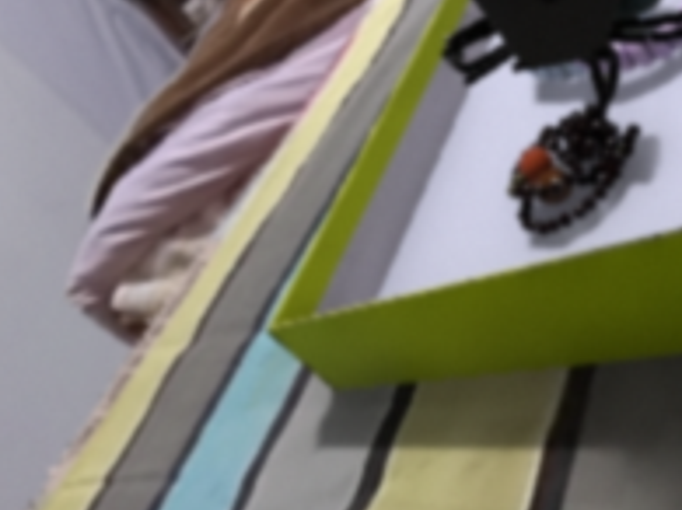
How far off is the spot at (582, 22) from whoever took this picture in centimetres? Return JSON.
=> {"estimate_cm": 13.8}
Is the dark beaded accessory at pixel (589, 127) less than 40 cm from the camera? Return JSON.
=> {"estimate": true}
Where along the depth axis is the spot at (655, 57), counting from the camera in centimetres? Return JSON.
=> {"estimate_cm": 22.7}
